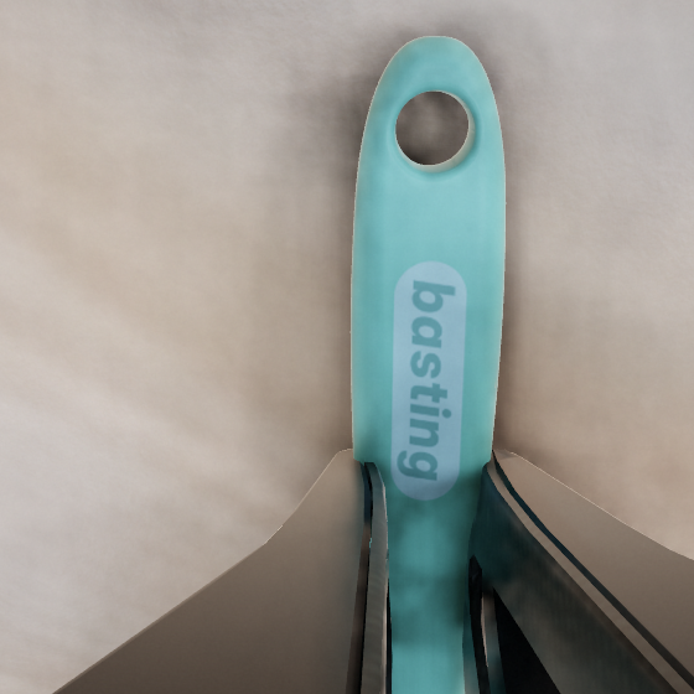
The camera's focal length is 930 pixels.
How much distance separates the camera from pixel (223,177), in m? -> about 0.095 meters
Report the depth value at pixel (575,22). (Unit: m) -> about 0.090 meters
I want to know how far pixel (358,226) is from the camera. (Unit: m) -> about 0.088 meters
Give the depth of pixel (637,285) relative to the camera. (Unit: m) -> about 0.099 meters
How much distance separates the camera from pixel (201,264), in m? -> about 0.098 meters
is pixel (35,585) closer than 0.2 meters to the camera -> yes
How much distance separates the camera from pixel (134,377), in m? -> about 0.102 meters
